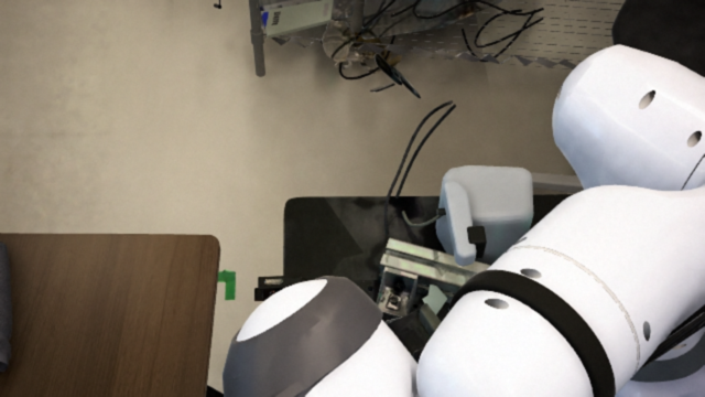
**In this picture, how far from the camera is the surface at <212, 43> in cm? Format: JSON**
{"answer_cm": 246.1}

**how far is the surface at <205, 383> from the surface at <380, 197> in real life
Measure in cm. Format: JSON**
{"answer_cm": 31.3}

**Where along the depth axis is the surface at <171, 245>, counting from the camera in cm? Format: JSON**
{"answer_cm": 119.3}

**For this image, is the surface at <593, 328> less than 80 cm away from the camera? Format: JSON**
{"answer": true}

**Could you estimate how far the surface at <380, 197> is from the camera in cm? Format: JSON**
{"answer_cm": 117.0}

